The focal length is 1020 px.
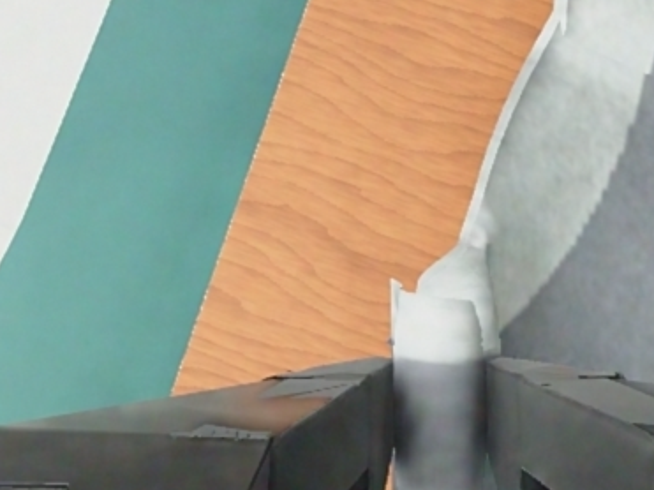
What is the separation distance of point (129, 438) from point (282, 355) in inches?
5.80

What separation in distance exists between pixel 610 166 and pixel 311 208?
0.068 metres

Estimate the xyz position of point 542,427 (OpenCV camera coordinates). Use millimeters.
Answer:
(24, 20, 111)

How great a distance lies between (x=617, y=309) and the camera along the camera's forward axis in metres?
0.193

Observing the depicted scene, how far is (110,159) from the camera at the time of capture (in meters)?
0.325

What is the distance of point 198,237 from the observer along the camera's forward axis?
0.319 meters

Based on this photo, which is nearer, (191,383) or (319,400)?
(319,400)

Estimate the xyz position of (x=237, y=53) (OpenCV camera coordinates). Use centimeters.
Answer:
(-2.8, -6.1, 32.7)

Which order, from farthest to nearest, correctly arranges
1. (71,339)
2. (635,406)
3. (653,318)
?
(71,339)
(653,318)
(635,406)

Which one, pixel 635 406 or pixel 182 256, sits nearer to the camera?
pixel 635 406

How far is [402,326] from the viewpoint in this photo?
0.468ft

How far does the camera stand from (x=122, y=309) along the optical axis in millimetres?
318

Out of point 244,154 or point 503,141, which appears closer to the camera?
point 503,141

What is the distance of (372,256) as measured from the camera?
22.5 centimetres

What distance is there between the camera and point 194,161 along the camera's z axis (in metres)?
0.323

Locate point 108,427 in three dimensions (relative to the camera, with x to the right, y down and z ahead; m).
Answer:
(-0.017, 0.014, 0.080)

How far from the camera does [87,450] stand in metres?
0.075

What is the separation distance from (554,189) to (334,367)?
0.242 ft

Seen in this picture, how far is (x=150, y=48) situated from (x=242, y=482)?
0.275 m

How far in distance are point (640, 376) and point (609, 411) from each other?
0.114m

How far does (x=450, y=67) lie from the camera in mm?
229

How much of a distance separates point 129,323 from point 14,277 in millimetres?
38

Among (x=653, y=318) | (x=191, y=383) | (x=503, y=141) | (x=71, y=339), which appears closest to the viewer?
(x=503, y=141)
